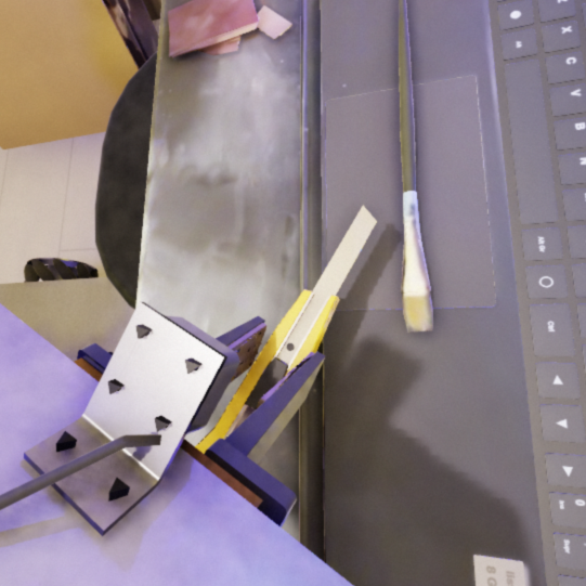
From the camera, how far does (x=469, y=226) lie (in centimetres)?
24.3

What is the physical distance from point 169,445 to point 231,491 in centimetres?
2.1

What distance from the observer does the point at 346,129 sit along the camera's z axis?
0.27 m

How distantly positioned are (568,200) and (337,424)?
151 millimetres

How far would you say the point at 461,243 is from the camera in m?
0.24

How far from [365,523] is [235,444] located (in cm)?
11.5

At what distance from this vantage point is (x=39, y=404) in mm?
112

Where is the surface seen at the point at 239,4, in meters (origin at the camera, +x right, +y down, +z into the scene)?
(-0.043, -0.214, 0.338)

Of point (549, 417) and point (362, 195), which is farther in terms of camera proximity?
point (362, 195)

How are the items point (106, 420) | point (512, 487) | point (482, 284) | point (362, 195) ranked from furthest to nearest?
point (362, 195)
point (482, 284)
point (512, 487)
point (106, 420)

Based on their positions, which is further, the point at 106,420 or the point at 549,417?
the point at 549,417

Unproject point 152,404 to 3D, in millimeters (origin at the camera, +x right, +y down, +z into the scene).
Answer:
(-35, 27, 107)

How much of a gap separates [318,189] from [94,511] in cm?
22.3

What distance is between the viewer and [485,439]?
0.22m

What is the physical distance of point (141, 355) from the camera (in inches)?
4.28

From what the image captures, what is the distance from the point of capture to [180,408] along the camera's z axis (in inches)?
4.13

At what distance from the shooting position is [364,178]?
25.9 cm
